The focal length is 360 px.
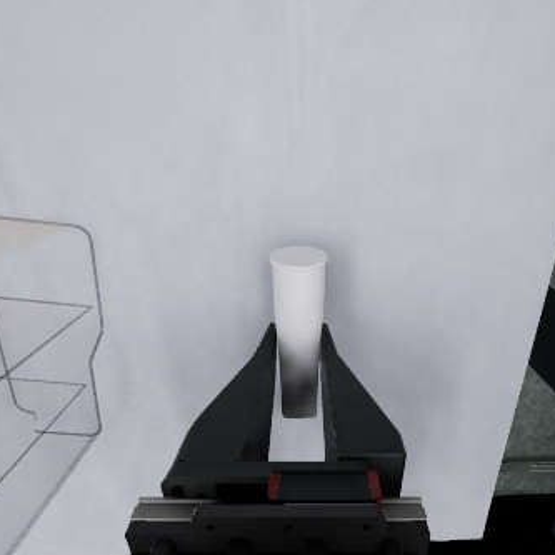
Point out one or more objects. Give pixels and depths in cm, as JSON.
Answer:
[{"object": "white tube bottle", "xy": [304, 285], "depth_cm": 14.9}]

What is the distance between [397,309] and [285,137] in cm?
11.0

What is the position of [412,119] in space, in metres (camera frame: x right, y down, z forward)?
(0.065, -0.072, 0.163)

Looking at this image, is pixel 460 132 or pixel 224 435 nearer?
pixel 224 435

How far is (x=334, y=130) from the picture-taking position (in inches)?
6.60

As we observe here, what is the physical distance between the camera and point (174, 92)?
0.551 feet

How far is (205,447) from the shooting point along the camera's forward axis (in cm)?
11.0

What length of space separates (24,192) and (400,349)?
0.217 m

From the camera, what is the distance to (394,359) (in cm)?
21.2

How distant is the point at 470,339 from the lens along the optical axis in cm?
20.3

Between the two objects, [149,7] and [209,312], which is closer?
[149,7]

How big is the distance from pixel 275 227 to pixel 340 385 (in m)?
0.090

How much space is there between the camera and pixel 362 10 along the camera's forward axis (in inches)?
5.89

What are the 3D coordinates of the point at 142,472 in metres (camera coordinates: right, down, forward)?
(-0.092, 0.141, 0.262)

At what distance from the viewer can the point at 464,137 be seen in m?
0.163

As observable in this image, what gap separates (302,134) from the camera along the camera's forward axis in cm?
16.9

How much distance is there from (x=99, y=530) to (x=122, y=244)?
0.243 meters
